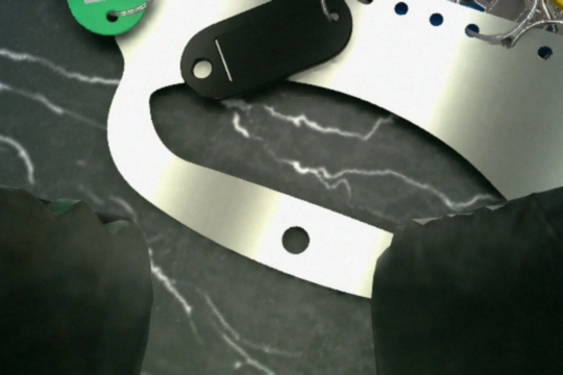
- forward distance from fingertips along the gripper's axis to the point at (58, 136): 4 inches.
